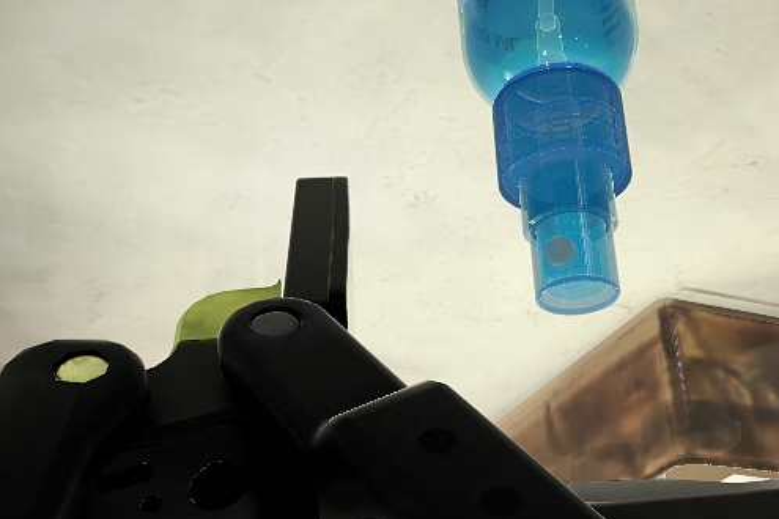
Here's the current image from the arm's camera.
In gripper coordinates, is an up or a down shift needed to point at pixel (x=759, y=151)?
Down
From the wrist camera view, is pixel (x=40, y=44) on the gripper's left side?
Yes
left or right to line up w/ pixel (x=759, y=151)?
Right
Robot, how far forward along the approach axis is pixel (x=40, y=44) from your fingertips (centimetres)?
About 16.4 centimetres
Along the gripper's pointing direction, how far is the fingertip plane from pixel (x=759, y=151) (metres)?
About 0.201 metres
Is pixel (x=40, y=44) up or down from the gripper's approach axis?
Down
